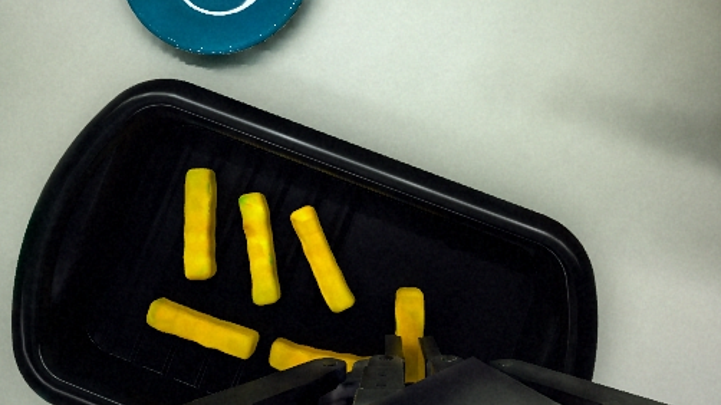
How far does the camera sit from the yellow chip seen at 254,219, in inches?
8.4 inches
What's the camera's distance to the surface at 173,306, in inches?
8.6 inches
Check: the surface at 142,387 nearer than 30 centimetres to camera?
yes
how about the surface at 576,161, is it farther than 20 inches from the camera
no
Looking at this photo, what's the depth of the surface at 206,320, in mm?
215 millimetres
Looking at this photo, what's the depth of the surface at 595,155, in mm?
217 millimetres
